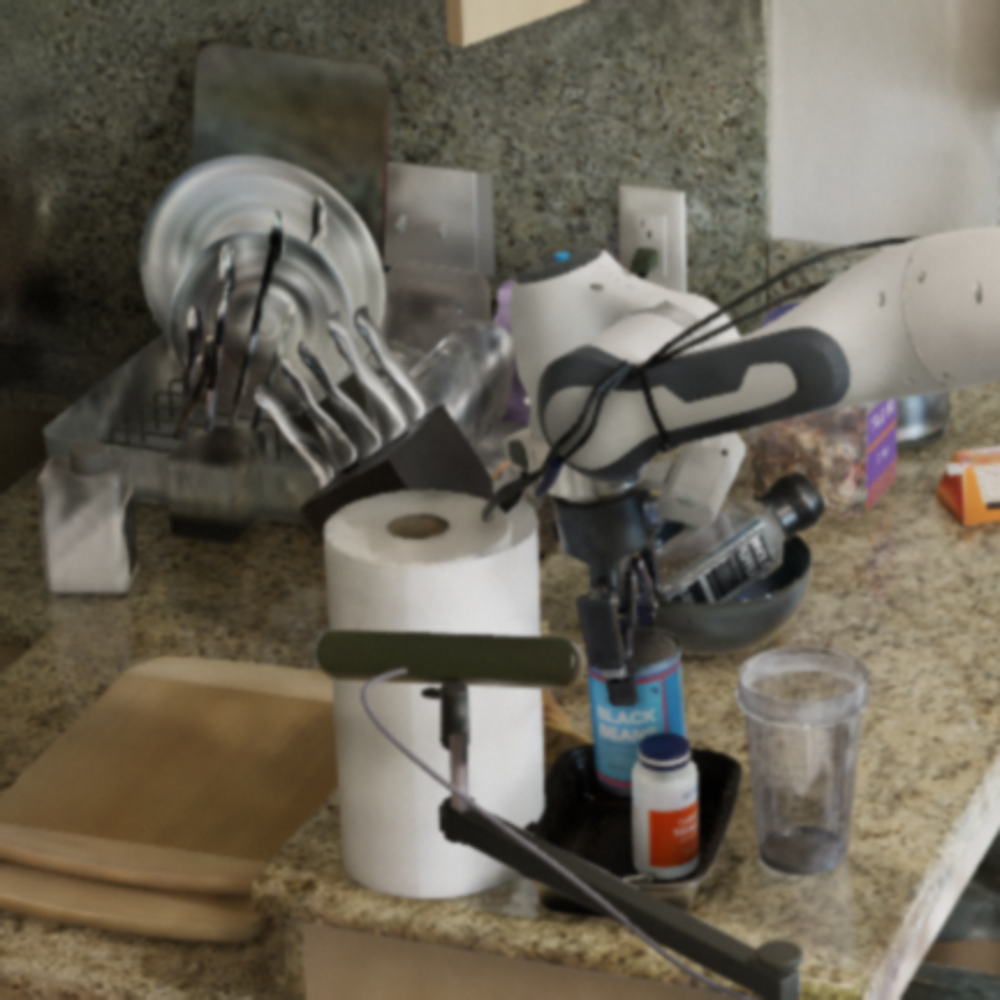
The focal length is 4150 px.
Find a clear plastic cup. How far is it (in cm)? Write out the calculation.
Location: (809, 753)
Endpoints: (804, 646), (804, 874)
Apparent span = 874 - 646 = 228 px
Actual span ~ 17.6 cm
Depth = focal length * actual span / apparent span = 4150 * 17.6 / 228 = 320.4 cm
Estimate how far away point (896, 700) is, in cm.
348.3
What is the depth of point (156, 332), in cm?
442.4
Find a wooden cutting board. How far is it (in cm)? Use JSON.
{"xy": [130, 903], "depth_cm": 335.1}
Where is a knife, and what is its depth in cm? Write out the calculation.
Location: (357, 422)
Endpoints: (304, 340), (375, 453)
Apparent span = sqrt((375 - 304)**2 + (453 - 340)**2) = 133 px
Actual span ~ 12.0 cm
Depth = focal length * actual span / apparent span = 4150 * 12.0 / 133 = 374.4 cm
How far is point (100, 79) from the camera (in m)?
4.322
